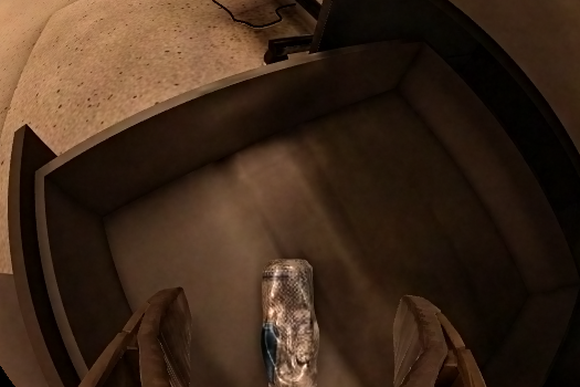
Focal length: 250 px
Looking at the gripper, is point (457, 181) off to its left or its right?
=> Right
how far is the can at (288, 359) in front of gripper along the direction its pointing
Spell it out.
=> Sixty-four millimetres
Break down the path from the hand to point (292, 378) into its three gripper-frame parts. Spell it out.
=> Five millimetres left, one hundred twenty millimetres down, forty-eight millimetres forward
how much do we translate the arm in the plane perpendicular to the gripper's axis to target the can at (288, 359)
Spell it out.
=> Eight millimetres left, one hundred ten millimetres down
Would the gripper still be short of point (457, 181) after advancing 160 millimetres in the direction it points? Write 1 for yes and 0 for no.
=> 1
